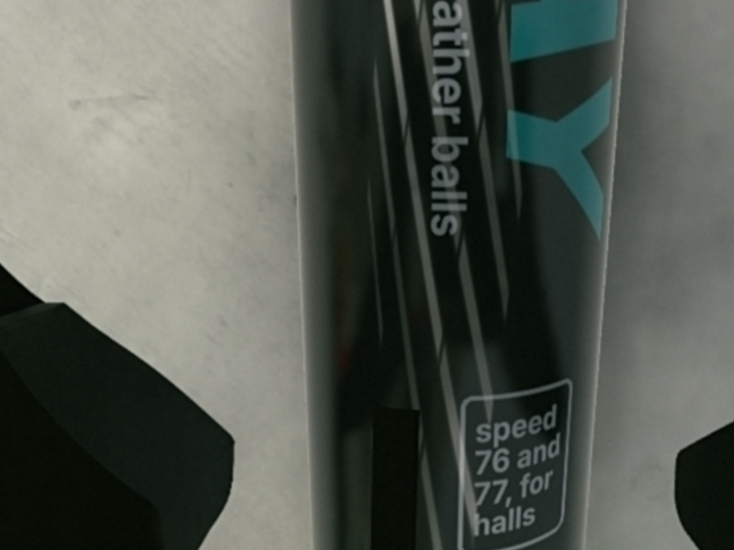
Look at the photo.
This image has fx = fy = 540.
Are the camera and the point at 500,316 separated by more than 5 inches? Answer yes or no.
No

How far into the scene is the point at 121,261, counting from the camera? Report lengths in inches. Roughly is fine.
7

Is it the case that the point at 594,525 is closer to the camera than the point at 436,453? Answer yes or no.
No

How far is the point at 570,508 from where the picture was taken? Report lengths in inches. Roughly is fine.
4

Please report the distance between the lens and the point at 259,78. Report lengths in inches. Roughly is fine.
6

Is the point at 227,146 less than 3 inches out from the lens? Answer yes or no.
No

